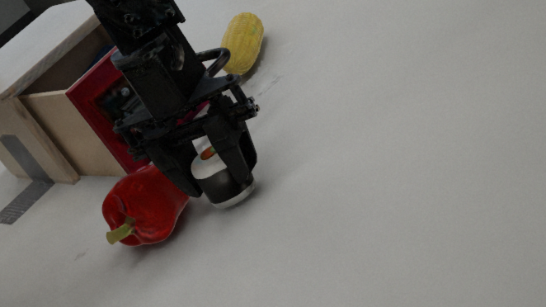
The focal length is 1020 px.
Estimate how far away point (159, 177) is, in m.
0.709
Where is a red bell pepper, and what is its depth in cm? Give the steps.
Pixel: (131, 202)
Edge pixels: (113, 187), (167, 236)
Size in pixels = √((167 − 113)² + (236 − 187)²) = 73 px
Real size ≈ 5.1 cm
Depth = focal length × real size ÷ size in pixels = 1020 × 5.1 ÷ 73 = 71.3 cm
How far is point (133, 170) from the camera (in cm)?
82.7
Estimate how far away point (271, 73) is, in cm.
84.5
